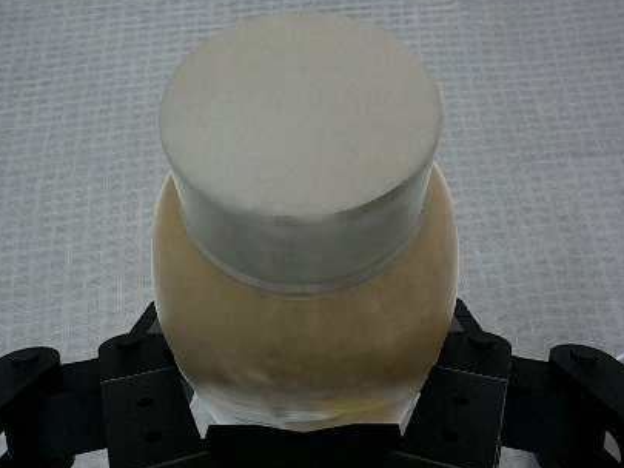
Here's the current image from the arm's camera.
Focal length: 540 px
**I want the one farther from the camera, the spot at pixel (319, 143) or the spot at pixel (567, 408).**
The spot at pixel (567, 408)

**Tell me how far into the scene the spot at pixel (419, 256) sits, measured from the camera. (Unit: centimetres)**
About 8.6 cm

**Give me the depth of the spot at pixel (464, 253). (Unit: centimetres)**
About 35.1 cm

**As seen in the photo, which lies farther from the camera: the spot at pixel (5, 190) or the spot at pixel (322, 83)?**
The spot at pixel (5, 190)

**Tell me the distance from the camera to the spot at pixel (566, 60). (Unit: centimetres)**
About 40.7 cm

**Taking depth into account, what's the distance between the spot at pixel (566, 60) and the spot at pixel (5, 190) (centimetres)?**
About 41.5 cm

